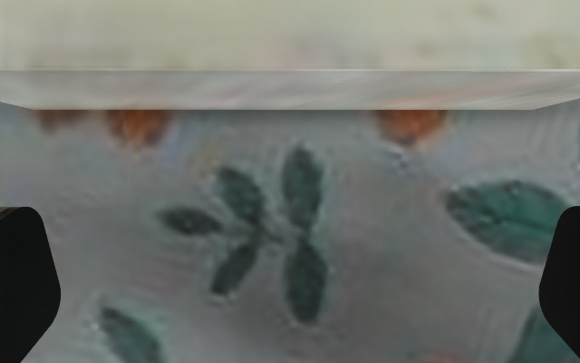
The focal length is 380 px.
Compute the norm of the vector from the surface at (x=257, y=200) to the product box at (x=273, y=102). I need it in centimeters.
Around 3.4 centimeters.
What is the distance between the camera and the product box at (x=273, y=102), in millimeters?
Around 111 millimeters.
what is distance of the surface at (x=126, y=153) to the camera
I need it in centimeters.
Around 12.6 centimeters.
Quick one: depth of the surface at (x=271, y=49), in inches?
Around 2.9 inches.
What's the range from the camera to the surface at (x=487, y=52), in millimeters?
Around 75 millimeters.
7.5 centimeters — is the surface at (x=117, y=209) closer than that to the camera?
No.
